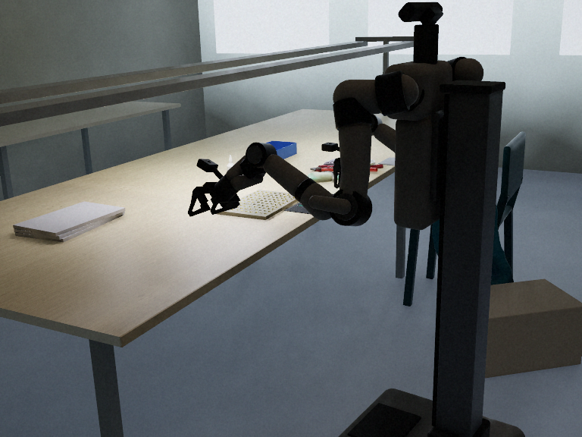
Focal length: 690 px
1. I want to know how far the grey jewellery display board at [269, 215] is from the camera.
231cm
2. Say which is nearer to the lens: the dark teal chair at [516, 163] or point [43, 219].
point [43, 219]
3. How far away from the viewer does point [427, 166] sit?
169cm
4. distance from camera to point [76, 334]?
156cm
5. Estimate depth: point [67, 283].
180cm
